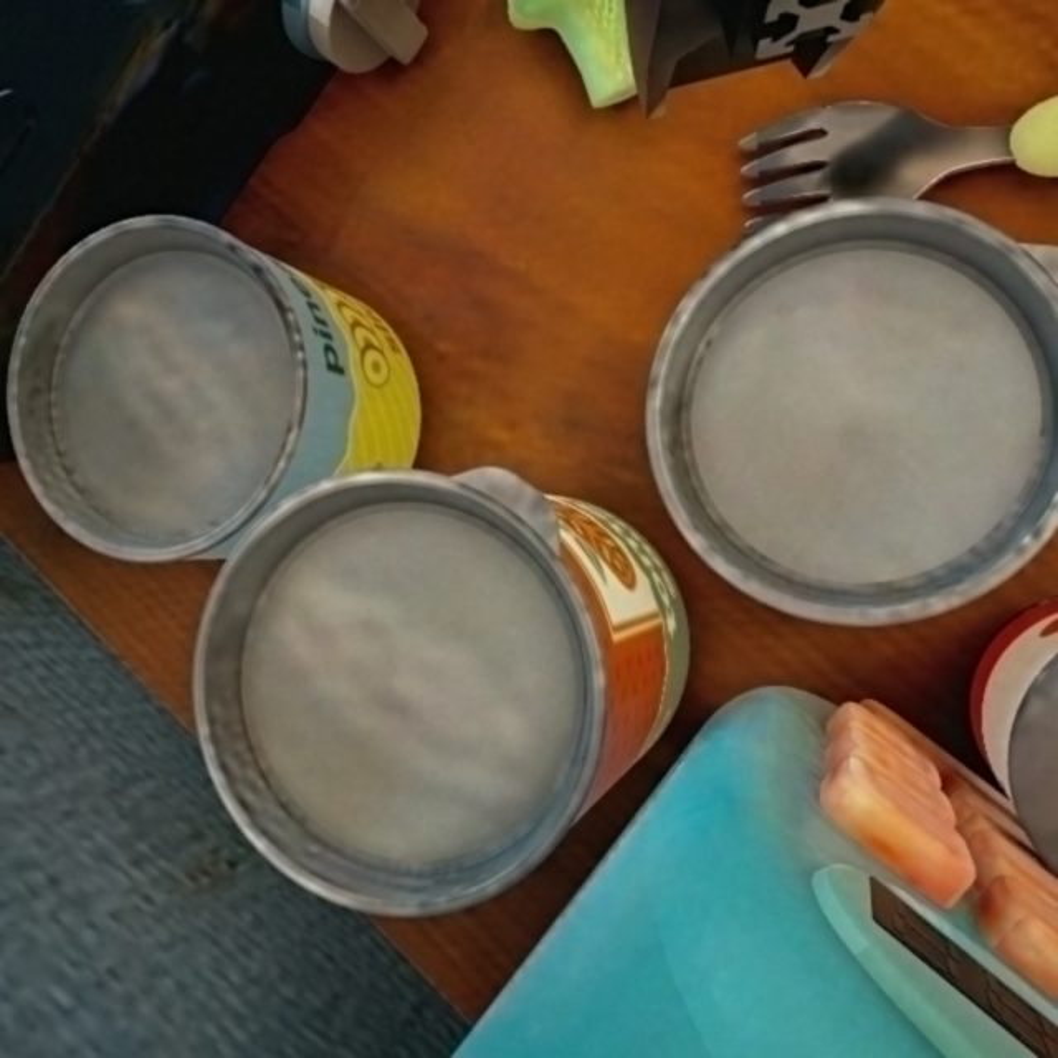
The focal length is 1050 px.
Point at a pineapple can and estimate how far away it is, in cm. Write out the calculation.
Pixel: (247, 369)
Edges: (20, 465), (355, 299)
Apparent size = sqrt((355 - 20)**2 + (465 - 299)**2) = 374 px
Real size ~ 7.5 cm
Distance from the camera = focal length * real size / apparent size = 1050 * 7.5 / 374 = 21.1 cm
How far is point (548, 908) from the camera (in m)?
0.234
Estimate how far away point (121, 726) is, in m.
0.261
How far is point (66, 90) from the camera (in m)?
0.223
